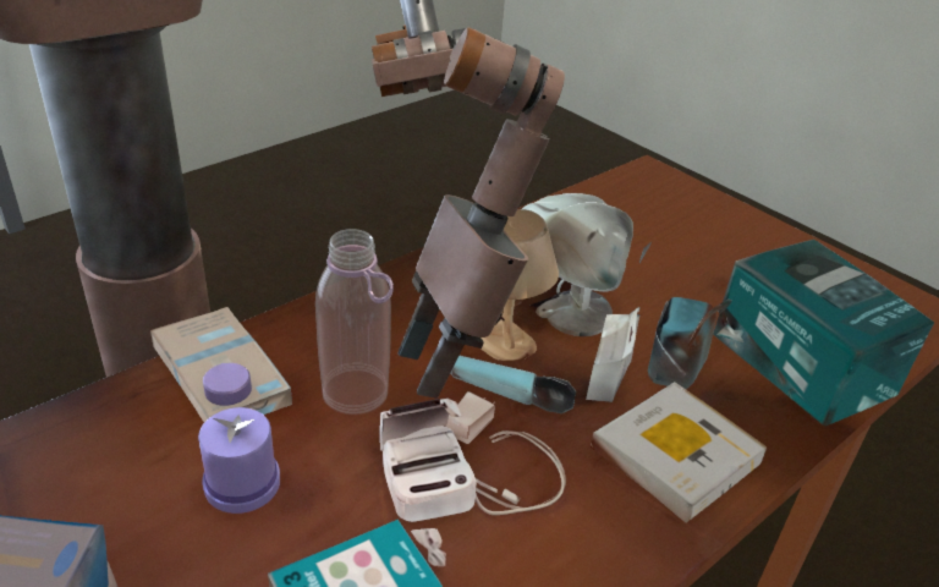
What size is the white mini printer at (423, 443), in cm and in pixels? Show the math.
True size ≈ 11.7 cm
Endpoints: (415, 403), (438, 517)
Size in the image = √((438 − 415)² + (517 − 403)²) = 116 px
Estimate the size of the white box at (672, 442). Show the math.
True size ≈ 13.3 cm
Endpoints: (631, 409), (729, 487)
Size in the image = √((729 − 631)² + (487 − 409)²) = 125 px
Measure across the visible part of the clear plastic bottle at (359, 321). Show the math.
True size ≈ 7.9 cm
Endpoints: (315, 320), (391, 323)
Size in the image = √((391 − 315)² + (323 − 320)²) = 76 px
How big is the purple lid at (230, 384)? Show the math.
True size ≈ 5.1 cm
Endpoints: (202, 384), (251, 384)
Size in the image = 251 − 202 = 49 px
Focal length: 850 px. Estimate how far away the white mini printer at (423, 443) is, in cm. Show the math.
Distance from the camera = focal length × true size ÷ size in the image = 850 × 11.7 ÷ 116 = 85.7 cm
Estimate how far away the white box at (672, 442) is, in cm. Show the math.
Distance from the camera = focal length × true size ÷ size in the image = 850 × 13.3 ÷ 125 = 90.4 cm
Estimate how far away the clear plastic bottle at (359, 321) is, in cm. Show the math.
Distance from the camera = focal length × true size ÷ size in the image = 850 × 7.9 ÷ 76 = 88.4 cm
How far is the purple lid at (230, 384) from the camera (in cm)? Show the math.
Distance from the camera = focal length × true size ÷ size in the image = 850 × 5.1 ÷ 49 = 88.5 cm
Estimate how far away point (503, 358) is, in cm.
104.8
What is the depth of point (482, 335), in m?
0.775
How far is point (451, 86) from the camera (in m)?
0.741
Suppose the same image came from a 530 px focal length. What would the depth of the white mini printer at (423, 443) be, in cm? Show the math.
Distance from the camera = focal length × true size ÷ size in the image = 530 × 11.7 ÷ 116 = 53.5 cm
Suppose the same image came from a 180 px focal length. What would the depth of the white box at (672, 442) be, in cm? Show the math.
Distance from the camera = focal length × true size ÷ size in the image = 180 × 13.3 ÷ 125 = 19.2 cm
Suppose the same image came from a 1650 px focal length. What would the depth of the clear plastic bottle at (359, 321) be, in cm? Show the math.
Distance from the camera = focal length × true size ÷ size in the image = 1650 × 7.9 ÷ 76 = 171.5 cm
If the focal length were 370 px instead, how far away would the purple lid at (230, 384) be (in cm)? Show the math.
Distance from the camera = focal length × true size ÷ size in the image = 370 × 5.1 ÷ 49 = 38.5 cm
